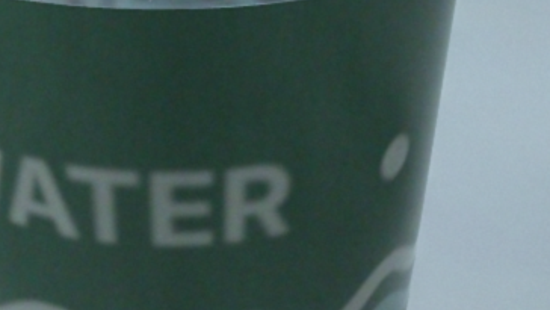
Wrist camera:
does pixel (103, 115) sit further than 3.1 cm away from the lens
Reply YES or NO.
YES.

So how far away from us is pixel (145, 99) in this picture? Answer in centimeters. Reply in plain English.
Looks like 7.3 cm.

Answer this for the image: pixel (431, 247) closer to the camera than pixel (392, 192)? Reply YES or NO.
NO.

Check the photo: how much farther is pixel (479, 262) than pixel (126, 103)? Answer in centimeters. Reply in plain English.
It's 16.8 cm deeper.

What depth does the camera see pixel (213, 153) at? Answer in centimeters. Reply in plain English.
That's 7.7 cm.

